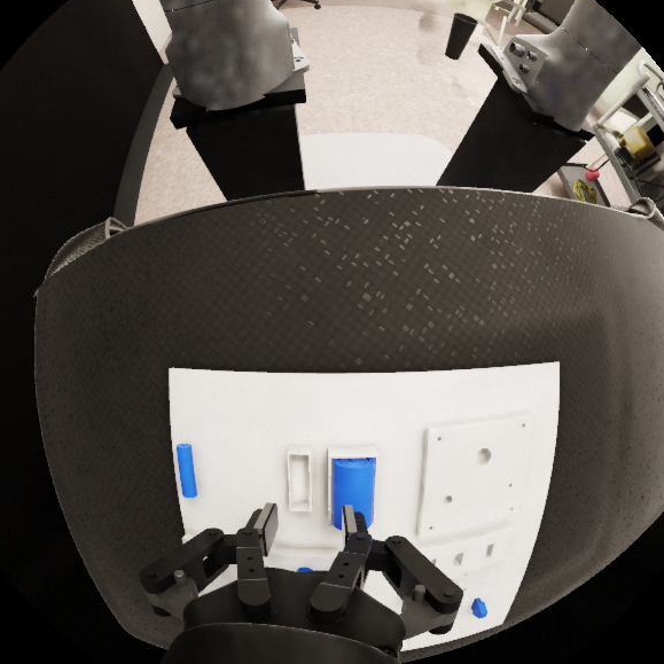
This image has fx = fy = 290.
**Can you tell me which is farther away, point (541,475) or point (226,16)? Return JSON.**
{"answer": "point (541,475)"}

**I want to know how far the narrow blue cylinder @ (192,489) is from the camera. [inches] No need to be exact. Return JSON.**
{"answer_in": 8}

**What's the depth of point (275,544) in this frame (inches)? No need to be exact. Return JSON.**
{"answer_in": 8}

**Quick one: depth of point (391,239) (inches)? No need to be exact. Return JSON.**
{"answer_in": 10}

**How far is point (153,429) to the narrow blue cylinder @ (192,489) (inches)? No need to be exact. Return JSON.**
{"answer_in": 3}

